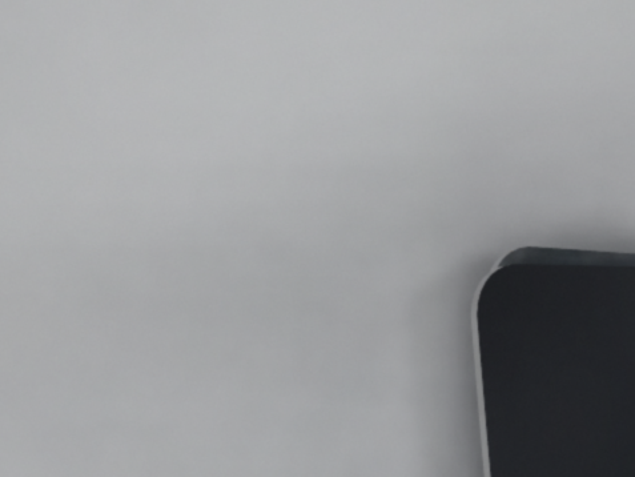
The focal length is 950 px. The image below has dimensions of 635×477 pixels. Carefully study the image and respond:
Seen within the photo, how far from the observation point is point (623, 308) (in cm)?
20.1

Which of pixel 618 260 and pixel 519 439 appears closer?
pixel 519 439

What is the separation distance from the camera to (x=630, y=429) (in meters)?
0.197

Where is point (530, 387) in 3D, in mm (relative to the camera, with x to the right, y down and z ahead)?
(42, 29, 186)

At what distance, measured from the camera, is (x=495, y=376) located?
0.183 meters

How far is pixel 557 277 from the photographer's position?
0.636 ft

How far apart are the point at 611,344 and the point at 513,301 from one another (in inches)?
1.04

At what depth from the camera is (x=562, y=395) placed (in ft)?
0.622

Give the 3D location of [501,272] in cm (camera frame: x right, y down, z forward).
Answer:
(3.6, 0.7, 18.7)

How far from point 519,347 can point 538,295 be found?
0.012 meters

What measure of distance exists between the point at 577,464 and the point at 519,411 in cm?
1.7

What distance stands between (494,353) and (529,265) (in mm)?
20

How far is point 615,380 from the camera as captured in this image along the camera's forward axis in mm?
197

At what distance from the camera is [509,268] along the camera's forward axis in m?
0.188

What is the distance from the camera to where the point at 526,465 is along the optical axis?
183 mm

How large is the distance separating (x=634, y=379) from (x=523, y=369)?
0.096 ft

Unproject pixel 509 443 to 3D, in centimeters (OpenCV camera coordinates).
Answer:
(3.6, 3.9, 18.2)

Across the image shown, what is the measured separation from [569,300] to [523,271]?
1.3cm

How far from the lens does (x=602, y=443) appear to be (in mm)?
192
